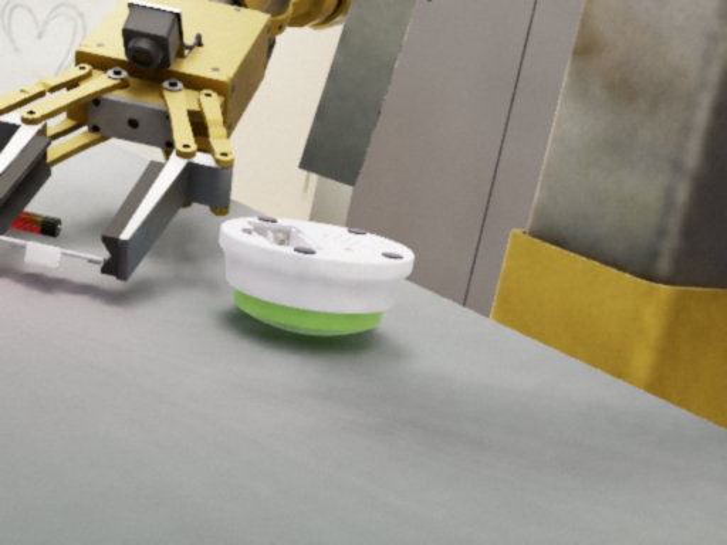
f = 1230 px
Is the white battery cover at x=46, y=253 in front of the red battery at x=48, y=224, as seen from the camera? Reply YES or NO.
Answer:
YES
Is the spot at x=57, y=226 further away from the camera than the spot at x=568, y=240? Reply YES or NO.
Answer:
NO
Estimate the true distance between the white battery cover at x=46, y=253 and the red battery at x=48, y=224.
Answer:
Roughly 0.106 m
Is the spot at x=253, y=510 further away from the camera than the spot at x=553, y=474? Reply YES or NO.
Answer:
NO
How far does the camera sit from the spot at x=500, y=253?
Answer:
Roughly 2.467 m
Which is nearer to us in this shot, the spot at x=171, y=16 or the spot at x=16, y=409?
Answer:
The spot at x=16, y=409
